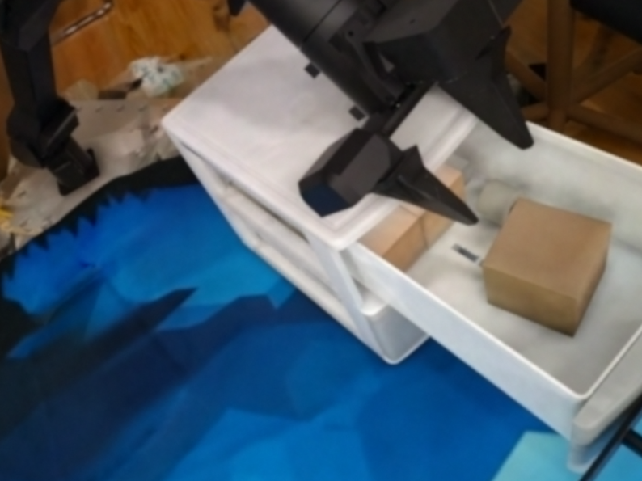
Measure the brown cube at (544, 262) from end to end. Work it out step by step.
Real size ~ 7.9 cm
Opposite edges: (522, 318), (566, 210)
Size in the image = sqrt((566 - 522)**2 + (318 - 210)**2) = 117 px
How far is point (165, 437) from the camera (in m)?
0.559
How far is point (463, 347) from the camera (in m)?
0.371
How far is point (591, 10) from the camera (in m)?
1.121
